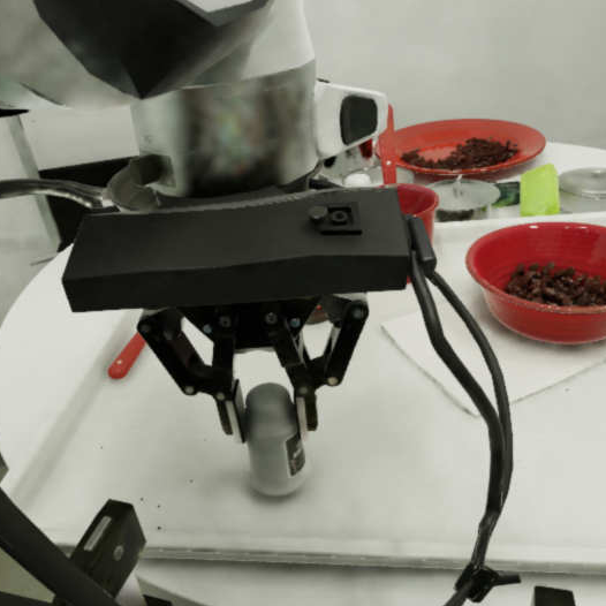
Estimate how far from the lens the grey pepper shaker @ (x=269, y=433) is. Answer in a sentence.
Its depth is about 37.4 centimetres.
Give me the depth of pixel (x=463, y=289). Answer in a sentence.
Pixel (x=463, y=289) sits about 62.0 centimetres away.
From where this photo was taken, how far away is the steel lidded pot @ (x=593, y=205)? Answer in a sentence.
The steel lidded pot @ (x=593, y=205) sits about 73.3 centimetres away.
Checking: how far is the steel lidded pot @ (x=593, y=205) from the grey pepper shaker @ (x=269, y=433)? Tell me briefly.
About 55.0 centimetres, straight-line.
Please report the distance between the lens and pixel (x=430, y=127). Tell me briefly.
Around 106.0 centimetres.
